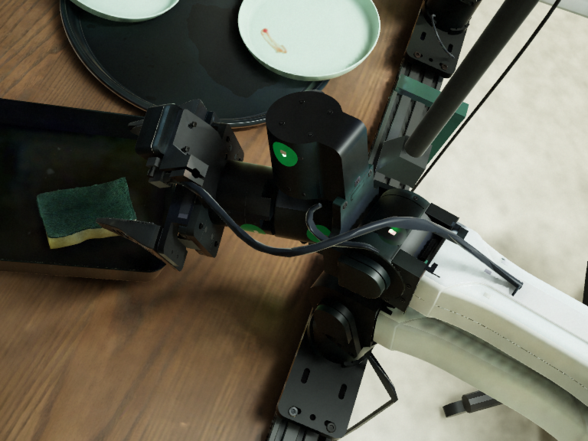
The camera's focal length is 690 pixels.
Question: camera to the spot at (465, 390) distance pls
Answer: 157.1 centimetres

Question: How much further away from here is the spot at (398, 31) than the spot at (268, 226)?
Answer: 41.6 centimetres

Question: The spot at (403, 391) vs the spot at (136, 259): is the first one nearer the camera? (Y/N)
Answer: N

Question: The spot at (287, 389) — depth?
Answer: 66.3 centimetres

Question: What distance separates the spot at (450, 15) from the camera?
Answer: 91.5 centimetres

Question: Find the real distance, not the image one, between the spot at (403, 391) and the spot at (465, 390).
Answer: 15.4 centimetres

